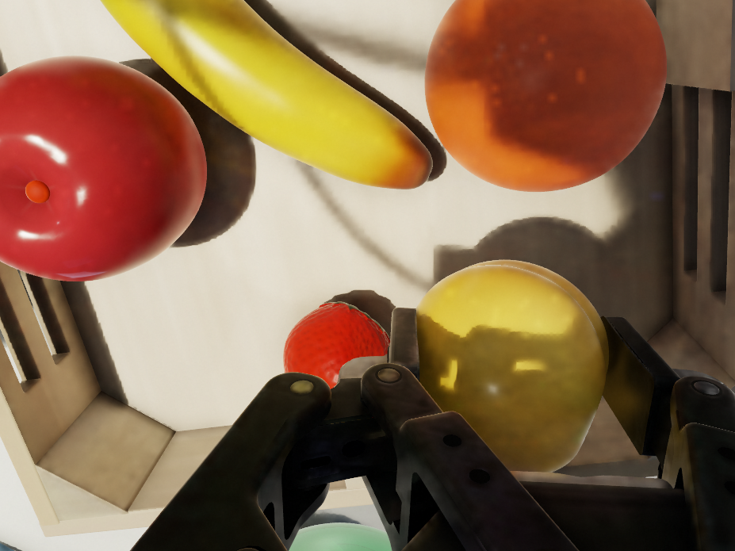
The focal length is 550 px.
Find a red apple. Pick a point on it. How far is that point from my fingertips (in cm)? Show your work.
Where the fingertips would meet: at (503, 337), depth ≈ 16.9 cm
Red apple: at (66, 162), depth ≈ 15.6 cm
Ahead = object depth - fingertip depth = 15.6 - 16.9 = -1.3 cm
Right of the fingertips ≈ -12.7 cm
Down from the fingertips ≈ -5.2 cm
Total distance = sqrt(ahead^2 + right^2 + down^2) = sqrt((-1.3)^2 + (-12.7)^2 + (-5.2)^2) = 13.8 cm
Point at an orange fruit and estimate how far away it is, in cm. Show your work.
Location: (524, 81)
Edge pixels: (424, 73), (666, 73)
Apparent size = 666 - 424 = 242 px
Real size ≈ 6.6 cm
Distance = focal length * real size / apparent size = 550 * 6.6 / 242 = 15.0 cm
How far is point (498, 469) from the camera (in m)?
0.085
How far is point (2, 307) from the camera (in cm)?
21.4
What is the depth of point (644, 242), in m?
0.226
